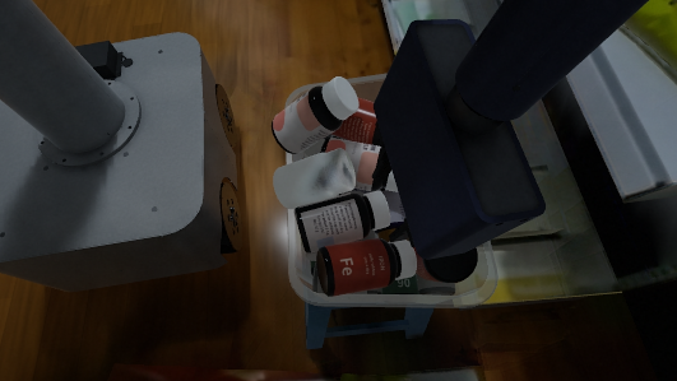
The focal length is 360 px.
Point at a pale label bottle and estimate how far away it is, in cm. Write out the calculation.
Pixel: (337, 230)
Edge pixels: (299, 231), (372, 211)
Size in the image = √((372 - 299)² + (231 - 211)²) = 76 px
Physical size ≈ 8.9 cm
Depth = focal length · physical size / size in the image = 360 · 8.9 / 76 = 42.2 cm
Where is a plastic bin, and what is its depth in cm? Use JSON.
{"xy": [487, 278], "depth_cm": 40.4}
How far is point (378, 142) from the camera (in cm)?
47.0
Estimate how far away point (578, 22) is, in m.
0.140
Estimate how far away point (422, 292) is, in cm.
49.2
